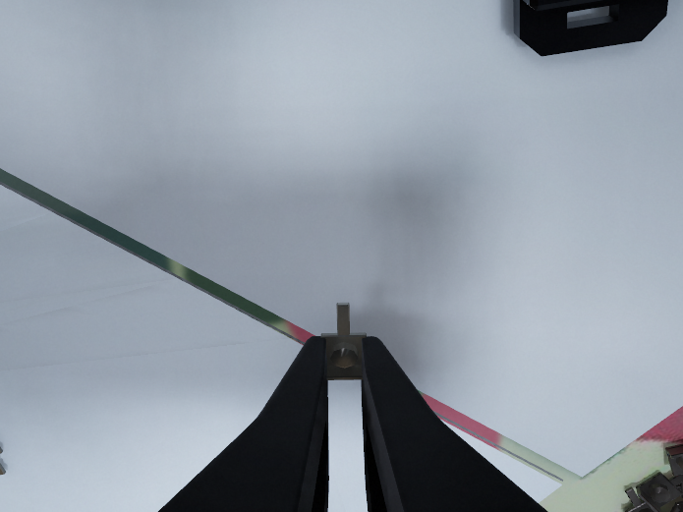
The dark clip near (654, 493): left or right of the hand? Answer in a sentence.
For alignment with the dark clip near (654, 493), the direction of travel is right.
How much farther forward along the gripper's axis is the dark clip near (654, 493) than the fingertips? (Unit: inches) Roughly is fine. Answer in a sentence.
Looking down the gripper's axis, the fingertips are behind the dark clip near (654, 493) by 1 inch.
